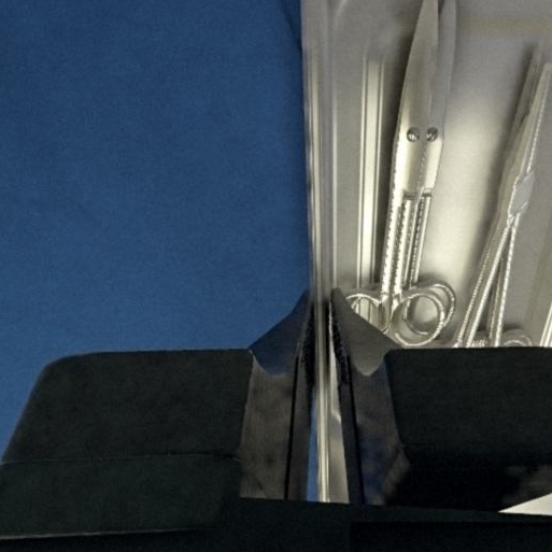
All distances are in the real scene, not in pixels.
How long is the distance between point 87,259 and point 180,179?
0.058 m

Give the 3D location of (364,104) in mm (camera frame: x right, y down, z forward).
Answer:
(33, -63, 137)

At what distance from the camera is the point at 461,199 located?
0.156 metres

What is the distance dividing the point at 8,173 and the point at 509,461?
0.640ft

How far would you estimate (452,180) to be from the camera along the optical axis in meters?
0.152

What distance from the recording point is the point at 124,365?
0.037 metres

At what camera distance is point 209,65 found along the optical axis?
154 mm

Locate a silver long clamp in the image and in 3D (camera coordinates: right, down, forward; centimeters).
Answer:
(524, 166), at (9.5, -4.2, 13.6)

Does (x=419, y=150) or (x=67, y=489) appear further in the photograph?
(x=419, y=150)

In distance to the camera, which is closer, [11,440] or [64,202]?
[11,440]

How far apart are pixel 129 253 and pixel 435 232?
0.455ft

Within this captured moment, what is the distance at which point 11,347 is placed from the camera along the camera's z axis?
0.681 ft

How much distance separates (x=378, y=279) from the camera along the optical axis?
0.554ft

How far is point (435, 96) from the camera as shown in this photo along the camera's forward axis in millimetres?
130

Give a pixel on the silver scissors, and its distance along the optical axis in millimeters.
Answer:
(416, 84), 124 millimeters

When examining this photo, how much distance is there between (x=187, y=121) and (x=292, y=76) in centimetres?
4.6

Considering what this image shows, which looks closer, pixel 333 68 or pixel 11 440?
pixel 11 440

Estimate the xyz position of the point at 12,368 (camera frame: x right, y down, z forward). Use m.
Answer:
(-0.130, 0.046, 0.214)

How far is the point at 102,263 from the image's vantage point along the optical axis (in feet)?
0.624
